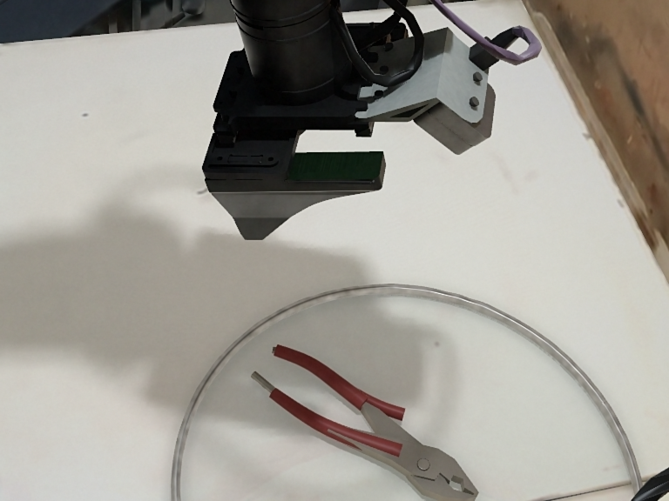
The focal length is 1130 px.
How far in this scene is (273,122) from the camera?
24.93 inches

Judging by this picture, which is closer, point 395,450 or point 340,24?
point 340,24

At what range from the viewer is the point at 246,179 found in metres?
0.633

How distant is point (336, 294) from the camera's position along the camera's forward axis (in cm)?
90.8

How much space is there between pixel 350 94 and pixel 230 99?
2.84 inches

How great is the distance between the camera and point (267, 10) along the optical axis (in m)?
0.582

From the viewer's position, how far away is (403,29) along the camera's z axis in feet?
2.254

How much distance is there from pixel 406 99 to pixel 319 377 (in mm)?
310

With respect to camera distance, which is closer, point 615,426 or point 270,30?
point 270,30

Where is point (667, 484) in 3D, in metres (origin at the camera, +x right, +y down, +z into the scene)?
(0.101, 0.071, 0.345)

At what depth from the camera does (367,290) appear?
914 mm

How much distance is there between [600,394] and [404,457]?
0.172 meters

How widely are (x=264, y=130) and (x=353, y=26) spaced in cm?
9.8

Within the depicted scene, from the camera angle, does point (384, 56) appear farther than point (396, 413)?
No

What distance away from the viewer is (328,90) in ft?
2.066

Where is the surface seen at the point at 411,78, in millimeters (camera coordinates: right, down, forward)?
(42, -94, 622)

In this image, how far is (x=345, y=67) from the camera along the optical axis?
0.633m
